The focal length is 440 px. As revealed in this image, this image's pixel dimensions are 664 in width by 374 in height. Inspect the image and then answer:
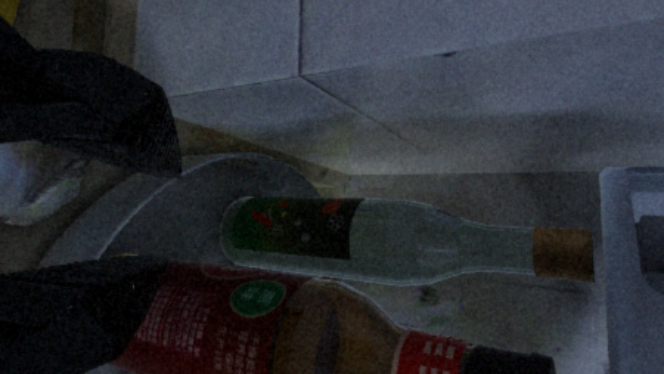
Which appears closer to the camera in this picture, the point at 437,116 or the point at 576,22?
the point at 576,22

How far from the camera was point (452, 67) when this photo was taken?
17.3 centimetres

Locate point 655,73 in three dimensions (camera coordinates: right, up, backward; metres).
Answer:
(0.122, 0.044, -0.166)

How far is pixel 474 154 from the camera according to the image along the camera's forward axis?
333 mm

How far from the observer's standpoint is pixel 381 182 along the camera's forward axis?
1.518 ft

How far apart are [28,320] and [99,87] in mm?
61

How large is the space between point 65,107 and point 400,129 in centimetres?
20.0

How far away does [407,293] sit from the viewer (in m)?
0.44

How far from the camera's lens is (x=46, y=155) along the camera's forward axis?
22.9 centimetres

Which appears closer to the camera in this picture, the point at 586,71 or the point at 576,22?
the point at 576,22

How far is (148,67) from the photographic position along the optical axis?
0.25 meters

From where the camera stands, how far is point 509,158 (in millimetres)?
340

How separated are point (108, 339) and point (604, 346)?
36.5cm

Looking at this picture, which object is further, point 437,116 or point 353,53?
point 437,116

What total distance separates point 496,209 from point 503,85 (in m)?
0.24

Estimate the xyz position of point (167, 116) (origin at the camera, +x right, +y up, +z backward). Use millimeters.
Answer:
(-62, 27, -164)

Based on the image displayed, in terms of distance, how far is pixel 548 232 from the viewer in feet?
0.81

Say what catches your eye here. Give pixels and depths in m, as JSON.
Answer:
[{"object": "red label soy sauce bottle", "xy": [294, 355], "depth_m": 0.171}, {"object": "white two-tier storage rack", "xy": [660, 346], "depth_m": 0.124}, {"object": "green label liquor bottle", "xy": [399, 252], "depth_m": 0.273}]
